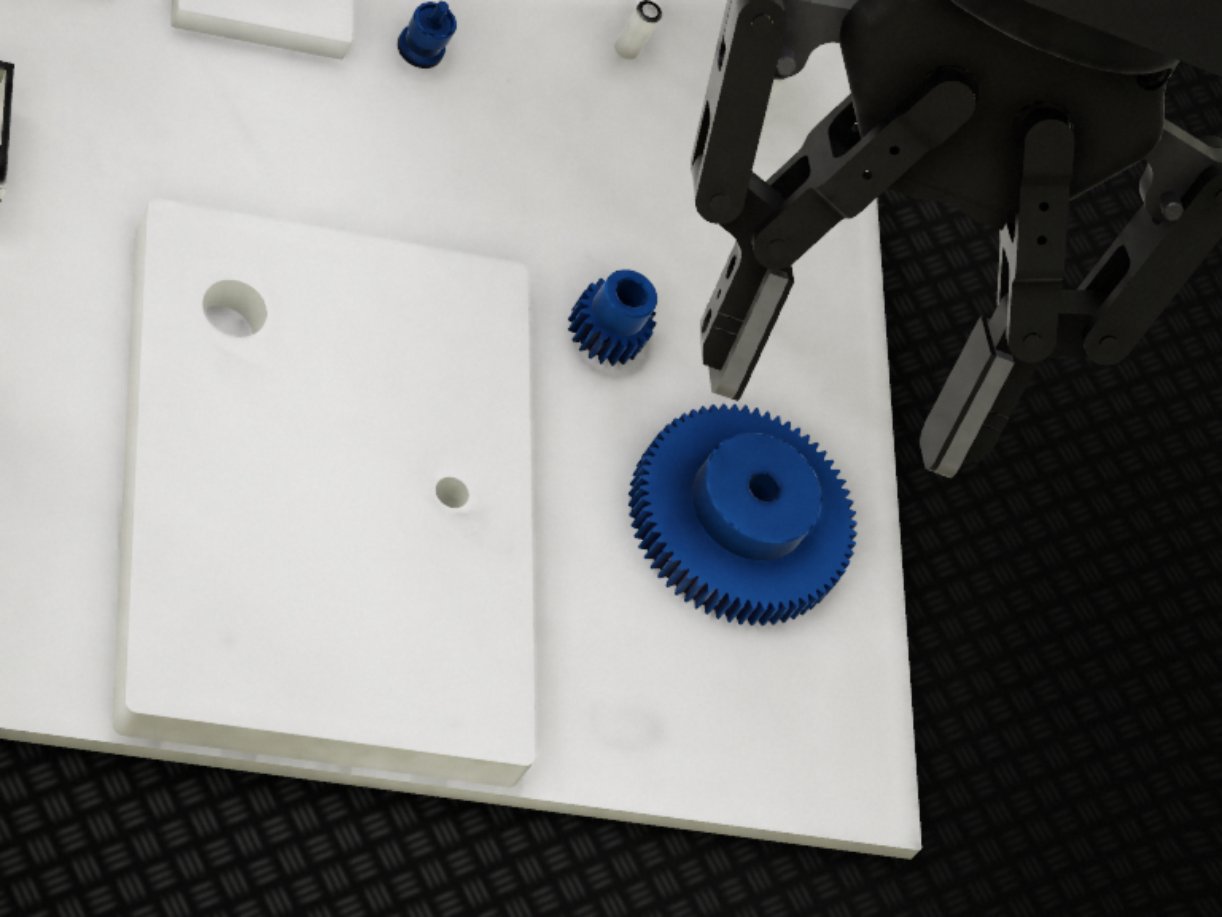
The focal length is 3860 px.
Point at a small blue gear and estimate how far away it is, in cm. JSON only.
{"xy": [629, 293], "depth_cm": 104.9}
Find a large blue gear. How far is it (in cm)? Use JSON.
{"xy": [764, 495], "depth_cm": 103.5}
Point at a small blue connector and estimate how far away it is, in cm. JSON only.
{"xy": [441, 24], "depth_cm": 107.2}
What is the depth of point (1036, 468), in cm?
109.6
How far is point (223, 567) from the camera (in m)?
0.964
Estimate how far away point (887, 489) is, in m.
1.065
